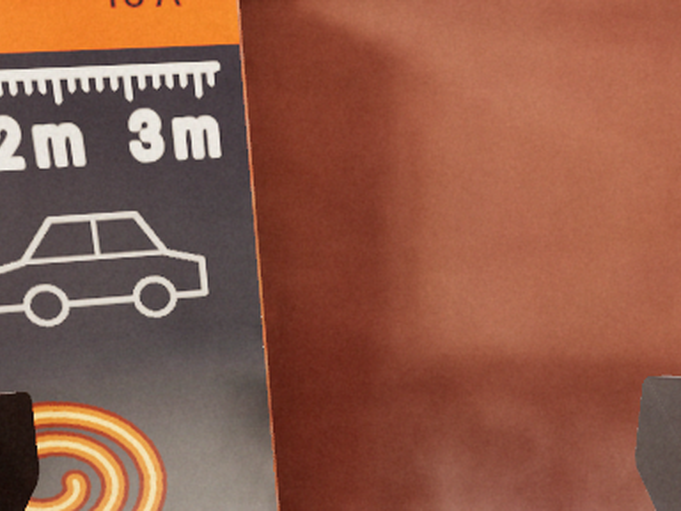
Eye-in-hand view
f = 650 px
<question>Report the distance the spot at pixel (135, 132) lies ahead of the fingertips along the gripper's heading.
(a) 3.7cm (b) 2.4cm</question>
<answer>(a)</answer>
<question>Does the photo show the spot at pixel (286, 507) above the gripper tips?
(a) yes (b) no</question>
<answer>(b)</answer>
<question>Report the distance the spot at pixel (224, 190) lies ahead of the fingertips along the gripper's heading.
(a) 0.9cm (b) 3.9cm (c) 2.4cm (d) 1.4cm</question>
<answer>(b)</answer>
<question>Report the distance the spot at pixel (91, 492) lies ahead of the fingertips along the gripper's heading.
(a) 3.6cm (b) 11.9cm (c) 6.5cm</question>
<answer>(a)</answer>
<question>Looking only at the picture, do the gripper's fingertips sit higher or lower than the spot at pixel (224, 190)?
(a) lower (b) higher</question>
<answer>(a)</answer>
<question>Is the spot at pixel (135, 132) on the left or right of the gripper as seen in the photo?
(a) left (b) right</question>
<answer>(a)</answer>
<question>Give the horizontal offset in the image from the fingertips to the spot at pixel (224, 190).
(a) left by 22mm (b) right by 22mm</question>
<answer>(a)</answer>
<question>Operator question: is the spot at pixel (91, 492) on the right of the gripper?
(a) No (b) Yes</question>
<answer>(a)</answer>
